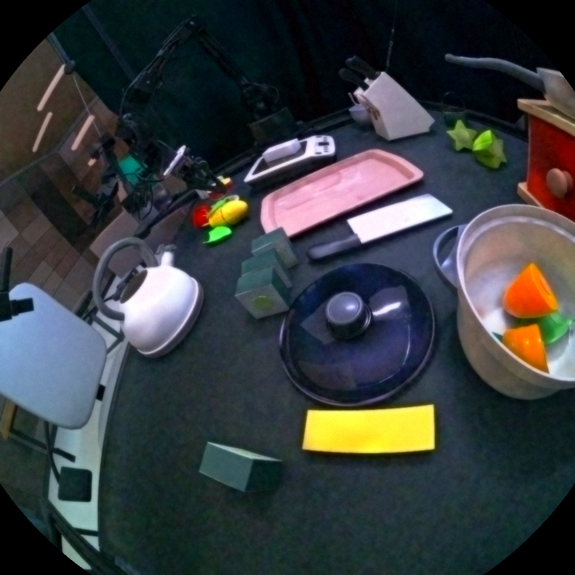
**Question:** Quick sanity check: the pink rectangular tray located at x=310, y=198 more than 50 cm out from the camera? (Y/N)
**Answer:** N

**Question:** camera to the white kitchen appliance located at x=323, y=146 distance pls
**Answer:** About 39.7 cm.

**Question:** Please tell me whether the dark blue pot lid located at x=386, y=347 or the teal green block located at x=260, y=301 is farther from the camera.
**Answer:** The teal green block lies farther out.

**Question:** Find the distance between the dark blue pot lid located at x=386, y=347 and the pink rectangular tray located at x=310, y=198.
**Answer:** About 25.3 cm.

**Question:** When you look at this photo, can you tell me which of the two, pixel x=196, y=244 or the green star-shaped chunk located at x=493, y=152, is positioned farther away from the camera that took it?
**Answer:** Probably pixel x=196, y=244.

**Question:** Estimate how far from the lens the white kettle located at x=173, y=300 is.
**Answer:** 24.3 cm.

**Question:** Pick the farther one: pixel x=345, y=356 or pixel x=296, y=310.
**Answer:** Farther: pixel x=296, y=310

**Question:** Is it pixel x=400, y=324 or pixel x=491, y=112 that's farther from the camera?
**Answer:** Pixel x=491, y=112 is further.

